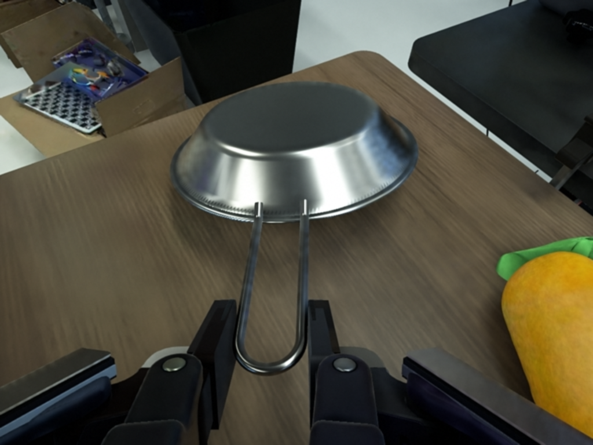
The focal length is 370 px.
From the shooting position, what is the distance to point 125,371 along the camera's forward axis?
6.35 inches

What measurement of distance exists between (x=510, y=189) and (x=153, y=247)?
208 mm

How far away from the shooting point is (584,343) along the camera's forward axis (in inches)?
5.20

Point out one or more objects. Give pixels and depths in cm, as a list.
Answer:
- black-white patterned board (73, 80): 110.7 cm
- silver metal pan (336, 131): 17.3 cm

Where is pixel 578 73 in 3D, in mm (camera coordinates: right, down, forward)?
(215, -114, 283)

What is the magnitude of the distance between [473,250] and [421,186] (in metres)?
0.048

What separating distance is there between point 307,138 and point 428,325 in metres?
0.104

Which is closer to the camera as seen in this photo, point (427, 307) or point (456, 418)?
point (456, 418)

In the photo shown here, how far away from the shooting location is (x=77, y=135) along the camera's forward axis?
3.455ft

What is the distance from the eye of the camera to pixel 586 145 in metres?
0.194

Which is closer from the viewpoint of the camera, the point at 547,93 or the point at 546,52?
the point at 547,93

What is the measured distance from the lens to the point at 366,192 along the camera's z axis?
0.167m

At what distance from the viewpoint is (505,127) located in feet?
0.840

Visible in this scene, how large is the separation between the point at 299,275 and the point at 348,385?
5.8 centimetres

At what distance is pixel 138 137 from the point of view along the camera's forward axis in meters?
0.247

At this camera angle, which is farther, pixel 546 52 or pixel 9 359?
pixel 546 52

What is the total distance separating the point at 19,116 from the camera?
1.086 meters

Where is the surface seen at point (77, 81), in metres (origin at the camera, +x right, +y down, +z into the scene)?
(-0.652, -0.421, 1.104)
